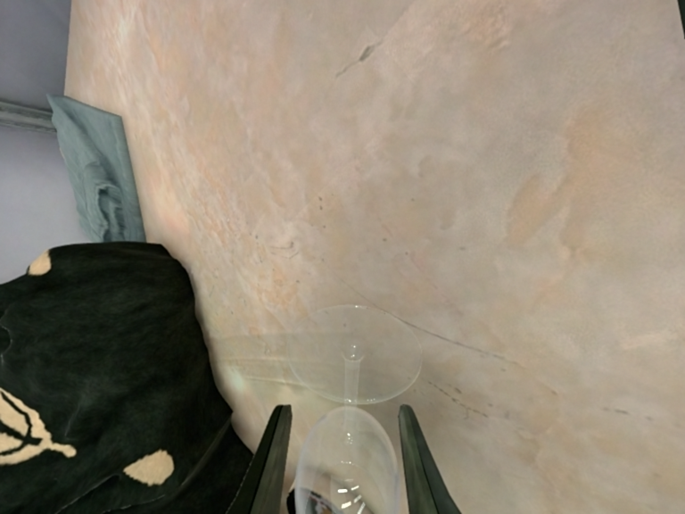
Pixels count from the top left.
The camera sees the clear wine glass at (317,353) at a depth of 3.8 inches.
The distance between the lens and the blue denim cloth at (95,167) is 10.6 inches.
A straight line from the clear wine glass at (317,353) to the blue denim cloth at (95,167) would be 15.6 inches long.
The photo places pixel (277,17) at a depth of 4.6 inches.
